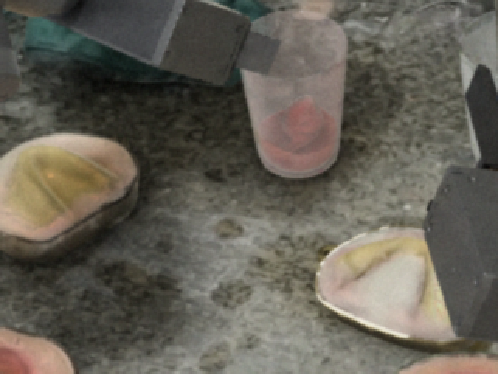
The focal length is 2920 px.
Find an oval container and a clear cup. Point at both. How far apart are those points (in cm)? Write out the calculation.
Oval container: pixel (44, 208), depth ≈ 183.7 cm
Clear cup: pixel (311, 124), depth ≈ 185.8 cm
Gap in the image plane ≈ 17.5 cm
Depth gap = 185.8 - 183.7 = 2.1 cm
Straight-line distance = sqrt(gap in the image plane^2 + depth gap^2) = sqrt(17.5^2 + 2.1^2) = 17.6 cm
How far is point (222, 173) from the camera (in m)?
1.900
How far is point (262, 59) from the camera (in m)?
1.805
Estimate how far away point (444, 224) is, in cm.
148.5
